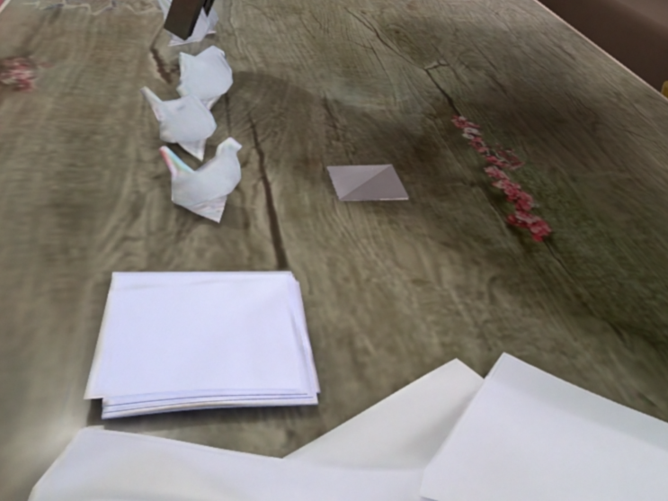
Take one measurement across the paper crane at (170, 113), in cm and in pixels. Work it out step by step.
Physical size ~ 4.9 cm
Endpoints: (145, 99), (210, 135)
Size in the image = sqrt((210 - 145)**2 + (135 - 99)**2) = 74 px
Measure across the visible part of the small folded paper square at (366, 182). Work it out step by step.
Physical size ~ 4.4 cm
Endpoints: (332, 183), (400, 182)
Size in the image = sqrt((400 - 332)**2 + (183 - 182)**2) = 68 px
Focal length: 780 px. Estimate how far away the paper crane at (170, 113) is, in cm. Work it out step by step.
Depth = focal length * physical size / size in the image = 780 * 4.9 / 74 = 51.6 cm
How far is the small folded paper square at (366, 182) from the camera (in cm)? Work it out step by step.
Depth = focal length * physical size / size in the image = 780 * 4.4 / 68 = 50.5 cm
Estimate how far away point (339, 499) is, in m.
0.273
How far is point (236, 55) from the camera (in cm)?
68.2
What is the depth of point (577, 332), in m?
0.379
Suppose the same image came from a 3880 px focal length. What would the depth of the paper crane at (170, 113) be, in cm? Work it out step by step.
Depth = focal length * physical size / size in the image = 3880 * 4.9 / 74 = 256.9 cm
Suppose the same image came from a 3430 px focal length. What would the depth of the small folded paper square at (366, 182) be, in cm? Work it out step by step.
Depth = focal length * physical size / size in the image = 3430 * 4.4 / 68 = 221.9 cm
